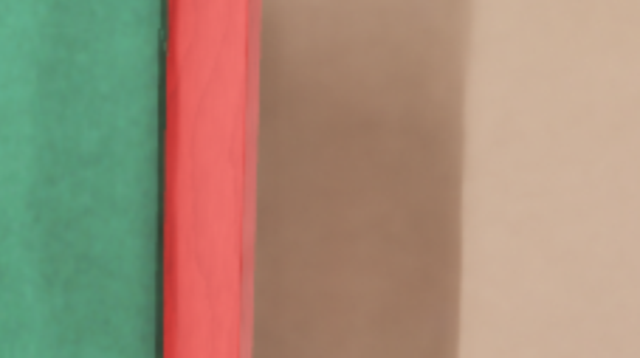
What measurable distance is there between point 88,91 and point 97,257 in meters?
0.032

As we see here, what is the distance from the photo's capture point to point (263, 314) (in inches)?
12.96

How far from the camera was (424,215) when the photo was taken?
32.7 cm

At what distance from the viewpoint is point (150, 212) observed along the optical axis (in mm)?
253

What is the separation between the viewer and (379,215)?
0.328 m

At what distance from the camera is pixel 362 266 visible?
1.075 ft

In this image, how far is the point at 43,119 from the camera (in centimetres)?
25.5

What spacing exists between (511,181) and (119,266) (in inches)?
4.49

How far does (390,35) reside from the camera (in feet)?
1.081

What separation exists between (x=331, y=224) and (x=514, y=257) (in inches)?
1.83

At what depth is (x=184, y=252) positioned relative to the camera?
0.257 meters

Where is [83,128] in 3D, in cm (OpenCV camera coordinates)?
(-4.6, -1.0, 25.5)

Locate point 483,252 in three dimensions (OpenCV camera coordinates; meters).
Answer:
(0.041, 0.018, 0.325)

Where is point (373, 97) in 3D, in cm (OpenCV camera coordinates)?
(1.3, -2.0, 32.9)

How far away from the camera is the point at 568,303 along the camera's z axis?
0.323 m
